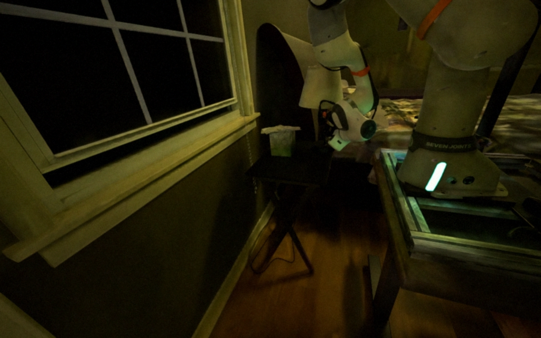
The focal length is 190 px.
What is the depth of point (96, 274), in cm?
46.6
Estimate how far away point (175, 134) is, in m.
0.782
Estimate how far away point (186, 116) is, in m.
0.735
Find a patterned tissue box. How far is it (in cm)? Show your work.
Pixel: (287, 147)
Opposite edges: (282, 130), (282, 156)
Size in pixels = 156 − 130 = 26 px
True size ≈ 13.4 cm
Distance from the camera = focal length × true size / size in pixels = 190 × 13.4 / 26 = 97.9 cm
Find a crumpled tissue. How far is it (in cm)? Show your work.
Pixel: (274, 129)
Opposite edges: (261, 130), (295, 126)
Size in pixels = √((295 − 261)² + (130 − 126)²) = 34 px
True size ≈ 17.9 cm
Distance from the camera = focal length × true size / size in pixels = 190 × 17.9 / 34 = 100.0 cm
